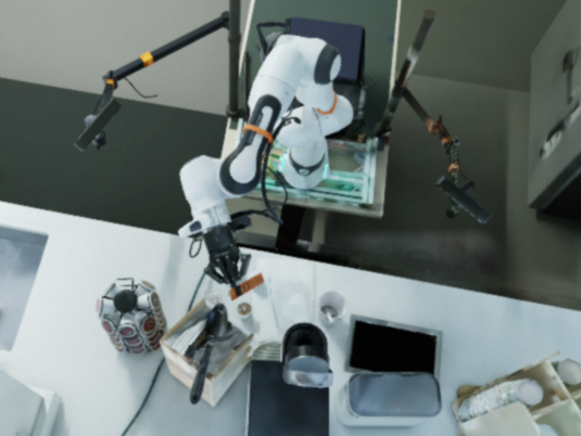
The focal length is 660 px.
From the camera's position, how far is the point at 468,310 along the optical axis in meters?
2.17

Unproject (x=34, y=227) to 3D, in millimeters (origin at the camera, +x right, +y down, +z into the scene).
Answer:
(-863, 31, 2150)

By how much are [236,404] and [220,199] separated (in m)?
0.70

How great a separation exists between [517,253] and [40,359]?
222.9cm

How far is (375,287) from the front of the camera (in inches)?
85.57

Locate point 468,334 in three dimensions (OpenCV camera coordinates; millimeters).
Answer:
(545, 363, 2138)

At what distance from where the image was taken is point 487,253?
3.23 m

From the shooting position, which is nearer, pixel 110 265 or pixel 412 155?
pixel 110 265

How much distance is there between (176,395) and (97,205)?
1.44 metres

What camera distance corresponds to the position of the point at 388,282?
218.5cm

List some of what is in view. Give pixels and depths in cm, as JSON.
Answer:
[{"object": "coffee machine", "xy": [287, 369], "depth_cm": 162.9}, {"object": "bin", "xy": [411, 392], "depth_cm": 182.7}, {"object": "wooden utensil organizer", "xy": [227, 373], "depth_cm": 175.7}]

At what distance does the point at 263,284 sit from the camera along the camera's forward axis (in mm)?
2140

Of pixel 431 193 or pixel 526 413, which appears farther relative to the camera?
pixel 431 193

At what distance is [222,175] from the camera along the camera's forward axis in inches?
60.70

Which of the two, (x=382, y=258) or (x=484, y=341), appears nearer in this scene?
(x=484, y=341)

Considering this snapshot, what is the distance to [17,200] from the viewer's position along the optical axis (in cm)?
311.5

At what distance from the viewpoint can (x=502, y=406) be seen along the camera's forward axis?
1.72m

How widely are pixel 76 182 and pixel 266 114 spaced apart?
6.169ft
